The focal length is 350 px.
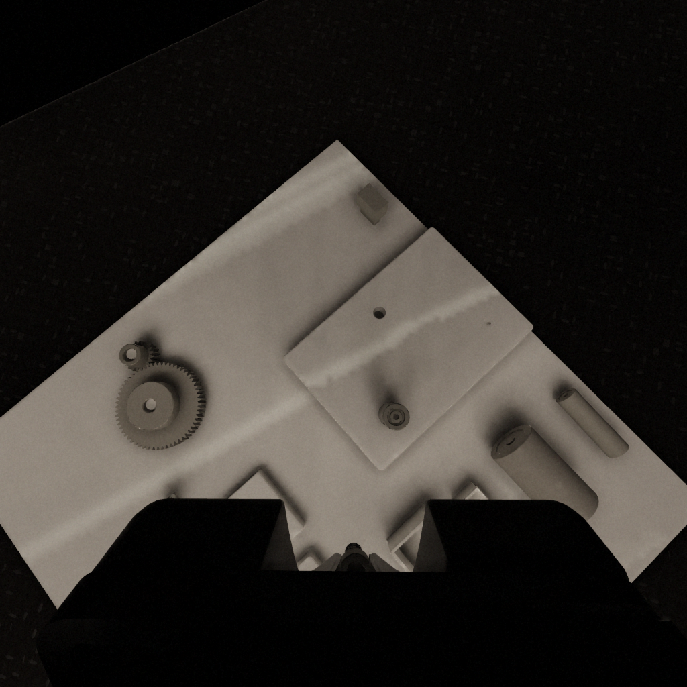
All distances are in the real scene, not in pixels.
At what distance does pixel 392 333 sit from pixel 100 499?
0.24 meters

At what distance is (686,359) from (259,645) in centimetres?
35.2

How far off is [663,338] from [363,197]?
0.826 feet

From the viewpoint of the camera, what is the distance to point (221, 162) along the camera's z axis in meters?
0.30

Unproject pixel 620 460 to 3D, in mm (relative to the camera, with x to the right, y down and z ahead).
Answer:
(196, 83, 248)

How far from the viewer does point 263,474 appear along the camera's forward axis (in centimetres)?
24.8

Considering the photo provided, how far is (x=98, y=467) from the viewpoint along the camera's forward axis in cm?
25.8

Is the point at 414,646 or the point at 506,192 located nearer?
the point at 414,646

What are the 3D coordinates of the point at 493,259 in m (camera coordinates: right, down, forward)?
(0.120, -0.067, 0.280)

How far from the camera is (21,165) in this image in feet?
0.99

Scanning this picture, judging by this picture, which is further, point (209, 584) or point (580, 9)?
point (580, 9)

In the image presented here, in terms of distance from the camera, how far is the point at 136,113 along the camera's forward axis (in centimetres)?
30.7

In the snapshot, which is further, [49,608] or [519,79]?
[519,79]

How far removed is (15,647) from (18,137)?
1.317 ft

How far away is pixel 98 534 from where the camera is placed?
25.0cm

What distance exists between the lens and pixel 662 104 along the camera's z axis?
11.66 inches

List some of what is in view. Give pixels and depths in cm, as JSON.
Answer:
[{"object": "large grey gear", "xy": [188, 402], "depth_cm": 25.3}, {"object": "large grey cylinder", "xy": [528, 467], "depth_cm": 21.9}, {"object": "slim grey cylinder", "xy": [589, 423], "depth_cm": 23.9}]

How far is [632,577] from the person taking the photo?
236 mm
